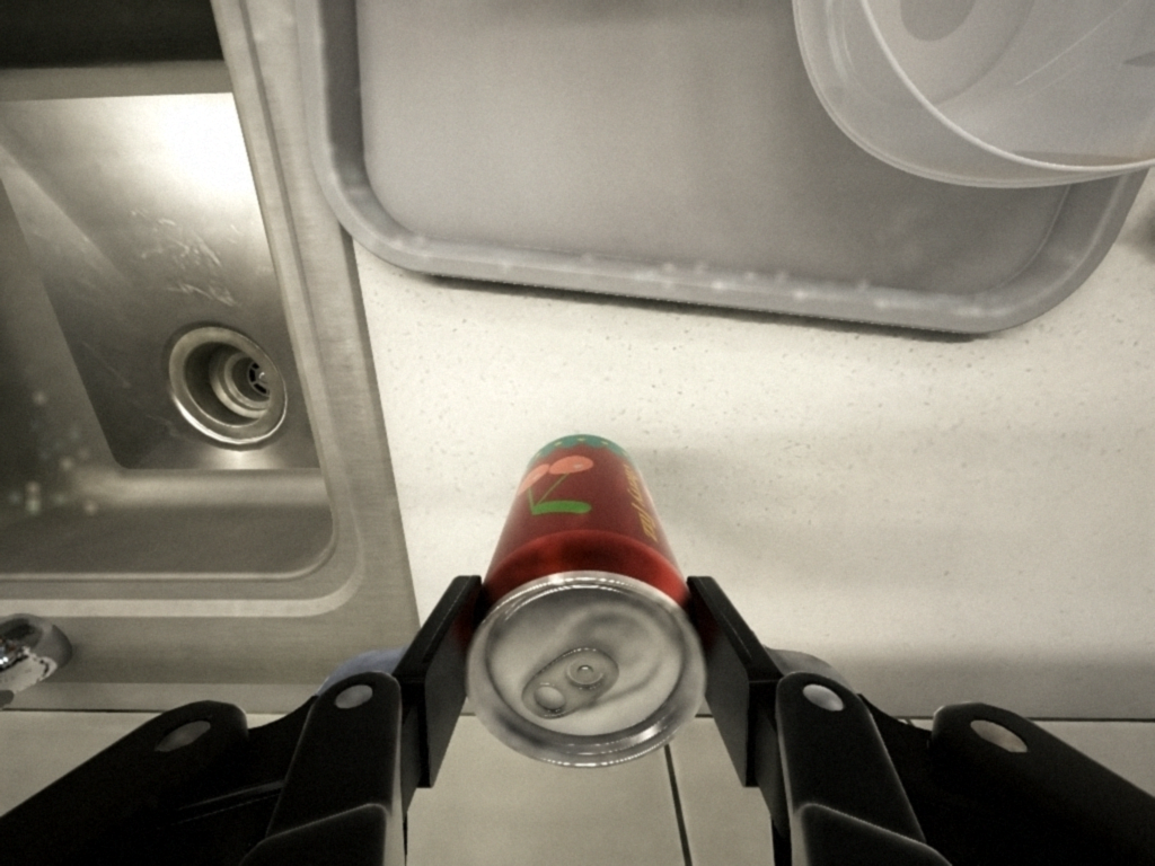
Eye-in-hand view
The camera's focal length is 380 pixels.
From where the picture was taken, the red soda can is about 3.0in away.
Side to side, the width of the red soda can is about 2.0in.
